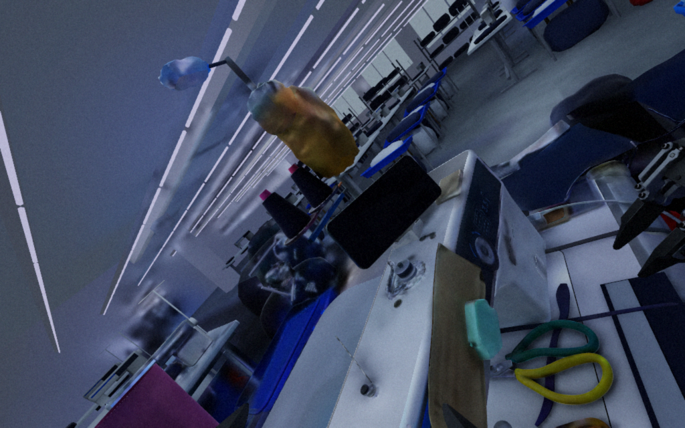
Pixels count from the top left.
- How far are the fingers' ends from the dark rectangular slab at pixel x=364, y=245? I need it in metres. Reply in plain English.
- The gap is 0.22 m.
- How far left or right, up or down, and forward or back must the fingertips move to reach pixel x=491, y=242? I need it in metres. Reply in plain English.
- To get to pixel x=491, y=242: 0.19 m to the right, 0.05 m up and 0.22 m forward.
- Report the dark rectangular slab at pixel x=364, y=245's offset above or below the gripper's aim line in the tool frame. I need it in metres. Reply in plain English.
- The TCP, moving up or down in the end effector's frame to center on the dark rectangular slab at pixel x=364, y=245, needs to go 0.05 m up.
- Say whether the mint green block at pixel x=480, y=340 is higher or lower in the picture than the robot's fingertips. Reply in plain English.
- In the picture, the mint green block at pixel x=480, y=340 appears higher than the robot's fingertips.
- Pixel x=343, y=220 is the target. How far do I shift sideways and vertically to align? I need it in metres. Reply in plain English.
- Go 0.00 m to the left and 0.08 m up.
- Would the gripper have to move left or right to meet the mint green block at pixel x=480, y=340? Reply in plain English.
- right
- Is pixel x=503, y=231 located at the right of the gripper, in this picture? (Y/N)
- Y.
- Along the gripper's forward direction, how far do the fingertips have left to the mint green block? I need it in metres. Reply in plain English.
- Approximately 0.11 m.
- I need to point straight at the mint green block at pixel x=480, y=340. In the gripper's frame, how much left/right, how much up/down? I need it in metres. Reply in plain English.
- The alignment correction needed for the mint green block at pixel x=480, y=340 in the gripper's frame is 0.12 m to the right and 0.02 m down.
